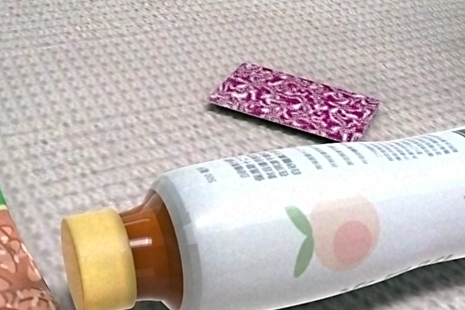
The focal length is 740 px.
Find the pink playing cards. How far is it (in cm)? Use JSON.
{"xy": [313, 115], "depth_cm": 40.2}
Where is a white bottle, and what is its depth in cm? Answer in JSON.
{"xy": [305, 225], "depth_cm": 25.0}
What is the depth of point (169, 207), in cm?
24.5
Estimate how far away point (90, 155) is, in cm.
35.4
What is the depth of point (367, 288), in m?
0.302
